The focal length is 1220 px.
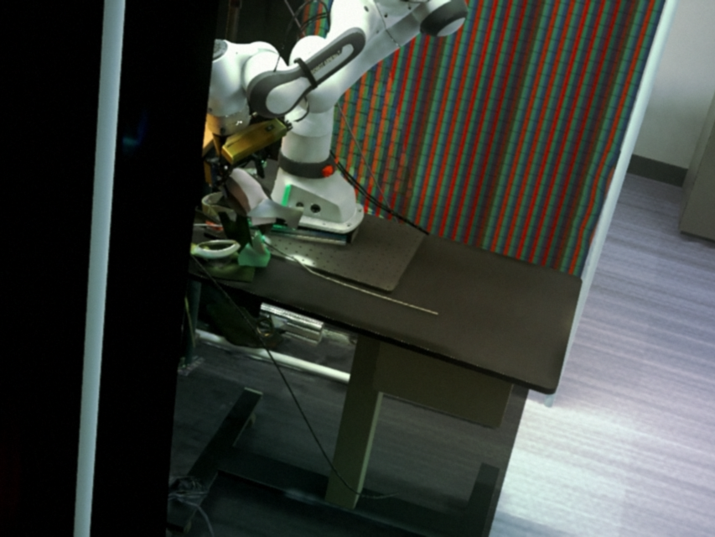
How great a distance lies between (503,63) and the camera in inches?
133.25

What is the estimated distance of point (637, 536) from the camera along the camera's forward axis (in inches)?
134.86

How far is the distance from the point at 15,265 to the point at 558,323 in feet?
3.881

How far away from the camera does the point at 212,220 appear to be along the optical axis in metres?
2.793

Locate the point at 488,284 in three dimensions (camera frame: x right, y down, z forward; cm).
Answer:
(30.2, 3.8, 280.8)

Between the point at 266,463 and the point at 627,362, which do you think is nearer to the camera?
the point at 266,463

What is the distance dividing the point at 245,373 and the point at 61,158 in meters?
1.751

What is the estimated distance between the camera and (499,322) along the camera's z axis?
2681 millimetres

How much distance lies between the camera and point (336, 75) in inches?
102.34

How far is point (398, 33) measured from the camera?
8.532 feet

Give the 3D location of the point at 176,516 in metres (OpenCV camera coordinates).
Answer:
(-0.457, 0.625, 3.085)

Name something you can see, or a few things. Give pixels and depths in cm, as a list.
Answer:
- curved white shell [245, 200]: 254.3 cm

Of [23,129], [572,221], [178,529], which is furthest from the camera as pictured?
[572,221]

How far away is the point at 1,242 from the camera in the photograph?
2.218m

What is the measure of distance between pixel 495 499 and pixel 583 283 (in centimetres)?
69.6

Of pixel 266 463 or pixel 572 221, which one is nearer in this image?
pixel 266 463

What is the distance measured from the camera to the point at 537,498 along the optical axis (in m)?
3.493

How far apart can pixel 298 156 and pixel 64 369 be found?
29.16 inches
